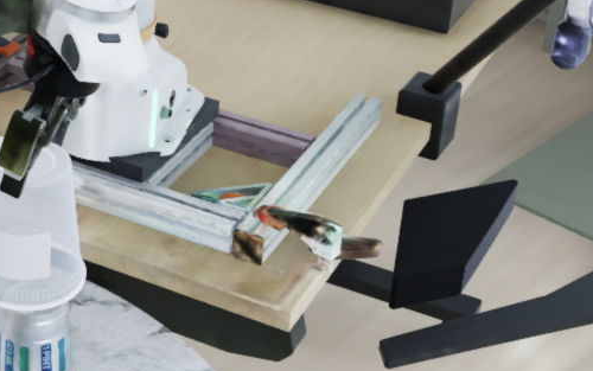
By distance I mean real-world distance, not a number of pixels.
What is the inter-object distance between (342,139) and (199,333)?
1.085 feet

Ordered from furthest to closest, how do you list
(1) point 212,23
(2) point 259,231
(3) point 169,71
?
(1) point 212,23
(3) point 169,71
(2) point 259,231

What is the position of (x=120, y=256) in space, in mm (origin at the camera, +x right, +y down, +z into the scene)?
(-205, 83, 1617)

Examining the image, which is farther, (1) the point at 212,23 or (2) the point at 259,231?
(1) the point at 212,23

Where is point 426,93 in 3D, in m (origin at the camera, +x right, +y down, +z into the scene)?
(0.181, -0.129, 1.955)

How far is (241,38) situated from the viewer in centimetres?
214.1

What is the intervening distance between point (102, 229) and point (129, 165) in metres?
0.084

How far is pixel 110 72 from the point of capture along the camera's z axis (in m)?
1.168

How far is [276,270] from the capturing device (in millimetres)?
1614

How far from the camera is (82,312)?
1.597 metres

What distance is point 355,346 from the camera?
2.808 meters

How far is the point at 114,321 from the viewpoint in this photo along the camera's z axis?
62.49 inches

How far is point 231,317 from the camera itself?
1632 mm

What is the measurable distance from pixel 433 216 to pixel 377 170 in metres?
0.130

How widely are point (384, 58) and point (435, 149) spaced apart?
0.705 ft

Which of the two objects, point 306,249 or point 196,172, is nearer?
point 306,249

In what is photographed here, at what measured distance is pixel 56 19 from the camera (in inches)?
46.36
